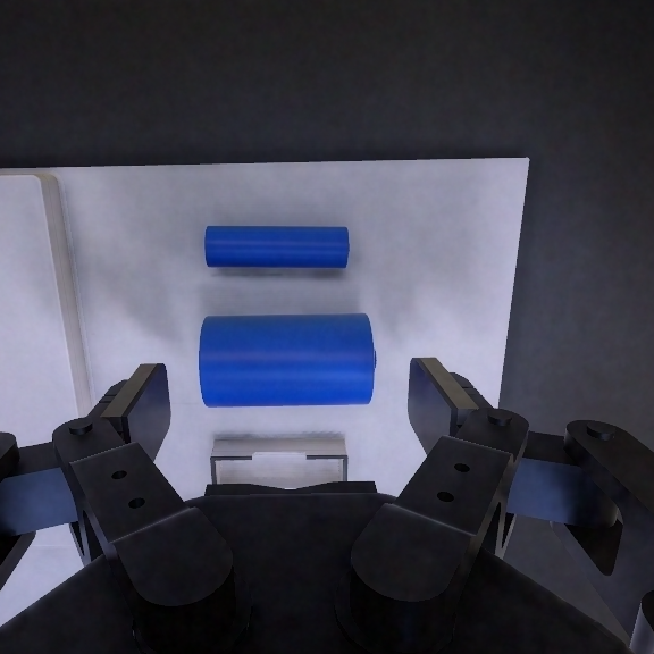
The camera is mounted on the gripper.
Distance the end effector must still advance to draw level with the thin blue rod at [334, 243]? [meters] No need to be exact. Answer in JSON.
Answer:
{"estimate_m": 0.02}
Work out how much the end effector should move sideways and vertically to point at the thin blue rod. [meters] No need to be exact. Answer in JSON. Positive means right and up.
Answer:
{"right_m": 0.02, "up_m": 0.04}
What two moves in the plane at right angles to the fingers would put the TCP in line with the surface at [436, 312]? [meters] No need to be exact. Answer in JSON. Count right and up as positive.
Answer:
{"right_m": 0.06, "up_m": 0.01}
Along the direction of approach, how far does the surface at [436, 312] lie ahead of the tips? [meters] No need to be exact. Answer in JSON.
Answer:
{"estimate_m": 0.04}
